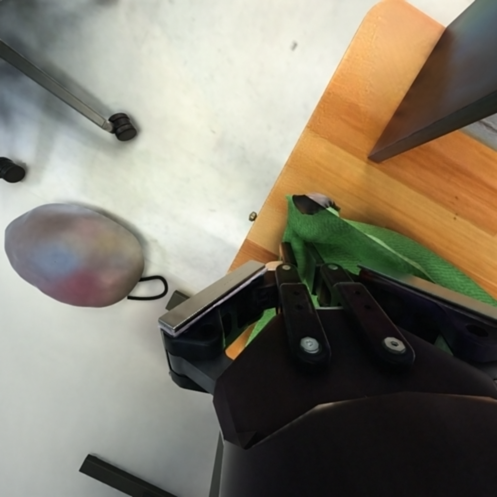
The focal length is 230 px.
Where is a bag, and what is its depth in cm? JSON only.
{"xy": [93, 277], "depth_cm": 64.5}
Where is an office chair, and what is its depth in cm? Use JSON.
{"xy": [123, 129], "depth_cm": 65.2}
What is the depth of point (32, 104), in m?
0.708
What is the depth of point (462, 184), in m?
0.167
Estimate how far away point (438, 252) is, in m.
0.176
